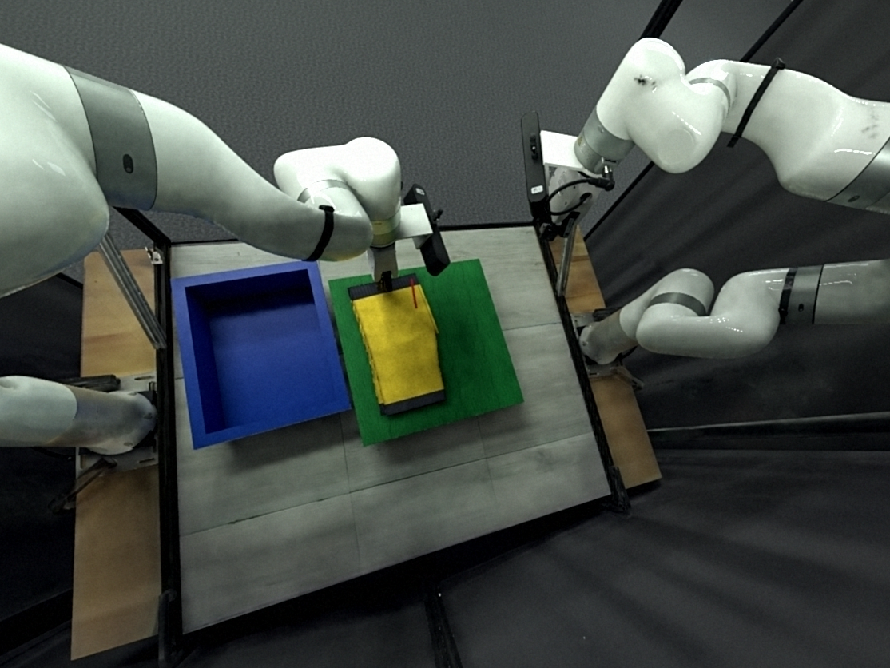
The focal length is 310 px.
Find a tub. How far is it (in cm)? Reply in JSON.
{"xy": [248, 357], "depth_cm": 68.8}
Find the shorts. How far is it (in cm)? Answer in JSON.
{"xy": [407, 358], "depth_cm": 67.9}
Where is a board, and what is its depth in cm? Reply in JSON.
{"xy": [482, 378], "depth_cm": 71.2}
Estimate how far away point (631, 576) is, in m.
0.54
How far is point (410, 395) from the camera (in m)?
0.66
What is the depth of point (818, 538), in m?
0.47
